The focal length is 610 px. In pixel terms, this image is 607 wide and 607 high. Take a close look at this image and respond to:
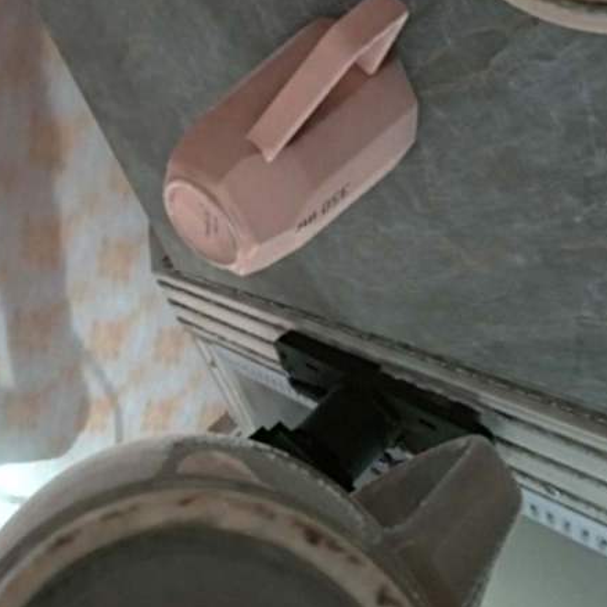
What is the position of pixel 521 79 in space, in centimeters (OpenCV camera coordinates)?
(7.9, -8.6, 28.3)

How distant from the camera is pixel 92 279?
0.642 metres

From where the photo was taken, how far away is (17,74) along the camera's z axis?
1.767 ft

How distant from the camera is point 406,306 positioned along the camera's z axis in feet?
1.401

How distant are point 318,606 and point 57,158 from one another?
1.990 ft

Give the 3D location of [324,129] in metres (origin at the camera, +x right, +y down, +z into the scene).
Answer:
(0.003, -0.074, 0.287)

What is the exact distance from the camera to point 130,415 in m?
0.727

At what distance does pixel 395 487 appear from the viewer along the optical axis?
0.150 meters

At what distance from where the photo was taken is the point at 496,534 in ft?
0.330

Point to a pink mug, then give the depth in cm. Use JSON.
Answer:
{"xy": [337, 117], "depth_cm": 29.0}

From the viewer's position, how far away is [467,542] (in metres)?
0.089

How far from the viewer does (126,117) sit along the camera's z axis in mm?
503
